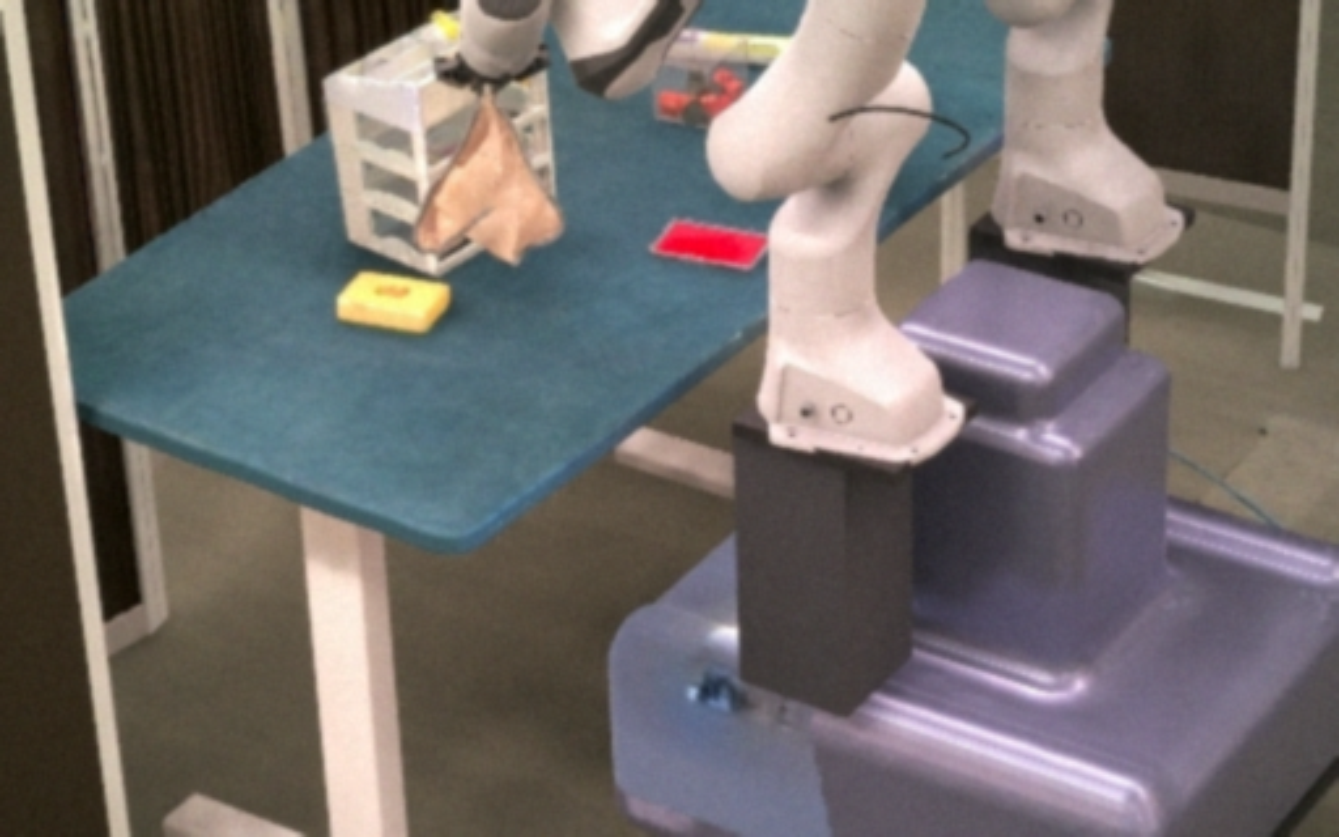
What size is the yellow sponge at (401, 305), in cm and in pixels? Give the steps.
True span ≈ 12.1 cm
Edge pixels: (340, 295), (446, 313)
Span in the image = √((446 − 340)² + (313 − 295)²) = 108 px
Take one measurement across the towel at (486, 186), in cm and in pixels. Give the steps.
True span ≈ 14.9 cm
Edge pixels: (413, 226), (530, 163)
Span in the image = √((530 − 413)² + (226 − 163)²) = 133 px
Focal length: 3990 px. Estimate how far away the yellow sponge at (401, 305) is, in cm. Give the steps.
Distance = focal length × true span / span in the image = 3990 × 12.1 / 108 = 447.0 cm
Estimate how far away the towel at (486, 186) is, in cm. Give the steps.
Distance = focal length × true span / span in the image = 3990 × 14.9 / 133 = 447.0 cm
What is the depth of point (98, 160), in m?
4.928
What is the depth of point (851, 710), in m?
4.378
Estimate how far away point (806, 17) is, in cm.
396.8
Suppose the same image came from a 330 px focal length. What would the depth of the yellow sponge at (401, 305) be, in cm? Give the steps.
Distance = focal length × true span / span in the image = 330 × 12.1 / 108 = 37.0 cm
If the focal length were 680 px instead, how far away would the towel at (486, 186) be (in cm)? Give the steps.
Distance = focal length × true span / span in the image = 680 × 14.9 / 133 = 76.2 cm
